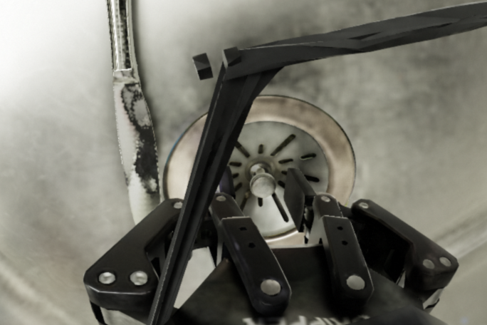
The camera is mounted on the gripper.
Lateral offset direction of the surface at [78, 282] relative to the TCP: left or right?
My answer: left.
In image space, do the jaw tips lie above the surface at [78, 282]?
Yes.
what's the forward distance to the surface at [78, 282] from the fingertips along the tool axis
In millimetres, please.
Roughly 6 mm ahead of the tips.
